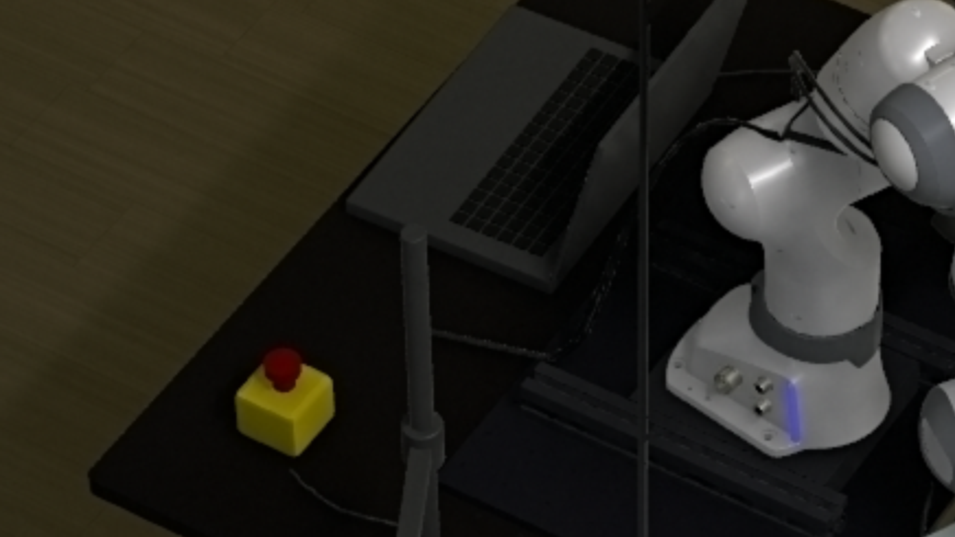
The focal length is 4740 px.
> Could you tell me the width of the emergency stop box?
about 0.09 meters
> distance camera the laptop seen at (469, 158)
about 5.00 meters
